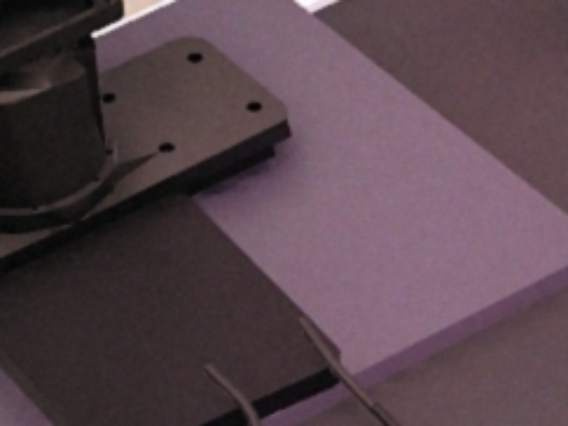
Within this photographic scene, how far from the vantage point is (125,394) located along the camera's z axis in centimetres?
183.1

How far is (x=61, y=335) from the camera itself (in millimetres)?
1858

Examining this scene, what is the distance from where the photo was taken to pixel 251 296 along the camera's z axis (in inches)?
73.57

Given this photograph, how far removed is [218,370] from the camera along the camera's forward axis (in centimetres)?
179.6

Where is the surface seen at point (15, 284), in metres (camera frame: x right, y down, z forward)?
(-0.098, 0.026, 1.882)

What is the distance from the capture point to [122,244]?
6.222 ft

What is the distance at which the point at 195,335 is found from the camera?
1.85 meters

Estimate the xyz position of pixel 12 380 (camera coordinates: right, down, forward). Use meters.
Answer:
(-0.098, 0.060, 1.856)

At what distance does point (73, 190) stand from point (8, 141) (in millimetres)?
37

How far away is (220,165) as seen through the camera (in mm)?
1925

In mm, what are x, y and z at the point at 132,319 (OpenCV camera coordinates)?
(-55, 39, 1863)

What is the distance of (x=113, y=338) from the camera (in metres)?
1.85

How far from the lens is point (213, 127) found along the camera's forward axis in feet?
6.34

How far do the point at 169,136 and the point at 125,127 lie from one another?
18 millimetres
